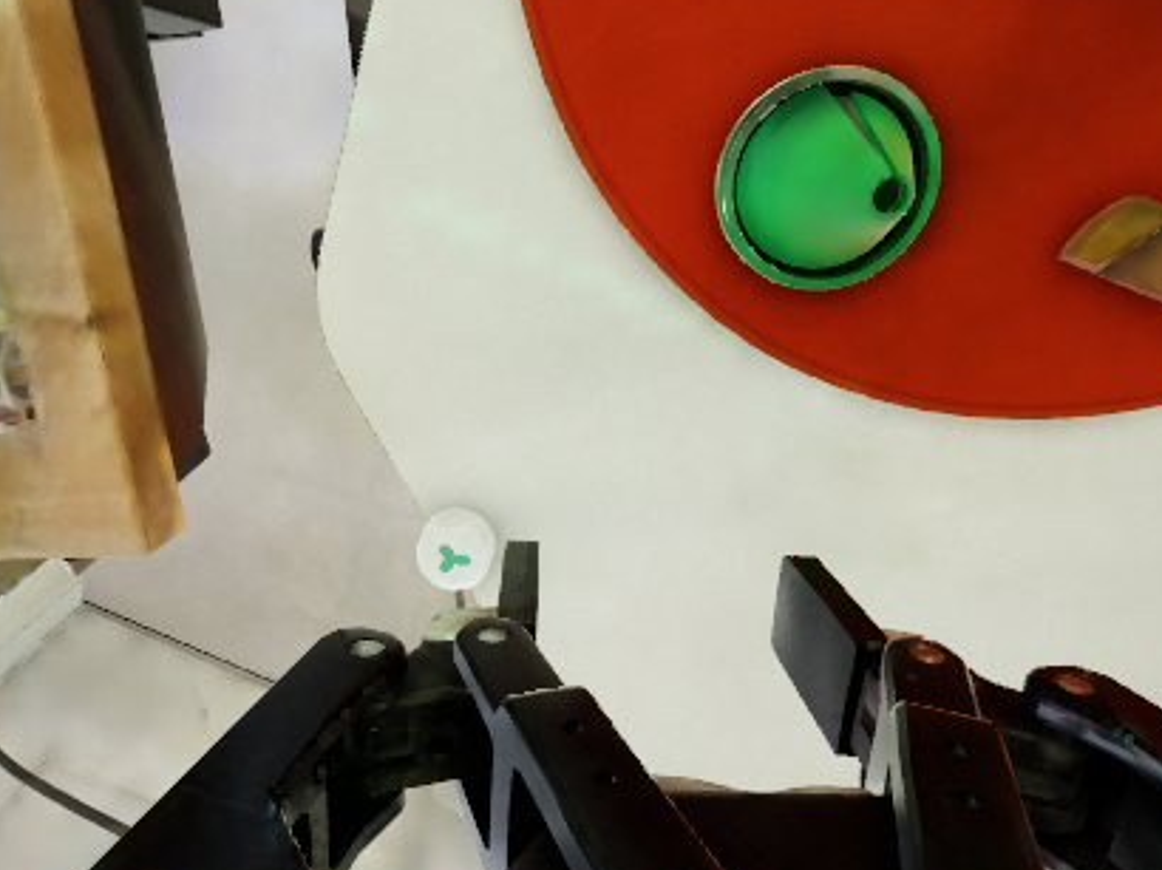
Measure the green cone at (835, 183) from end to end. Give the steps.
Real size ≈ 7.0 cm
Endpoints: (754, 102), (903, 251)
Apparent size = √((903 − 754)² + (251 − 102)²) = 211 px
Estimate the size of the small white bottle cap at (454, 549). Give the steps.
Real size ≈ 3.3 cm
Endpoints: (454, 507), (454, 588)
Apparent size = 588 − 507 = 81 px
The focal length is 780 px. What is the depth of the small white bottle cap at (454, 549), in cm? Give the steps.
Distance = focal length × real size ÷ apparent size = 780 × 3.3 ÷ 81 = 31.8 cm
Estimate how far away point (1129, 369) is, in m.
0.277
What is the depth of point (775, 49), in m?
0.253
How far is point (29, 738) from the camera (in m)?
1.014
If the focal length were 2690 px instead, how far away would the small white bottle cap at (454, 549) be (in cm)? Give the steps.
Distance = focal length × real size ÷ apparent size = 2690 × 3.3 ÷ 81 = 109.6 cm
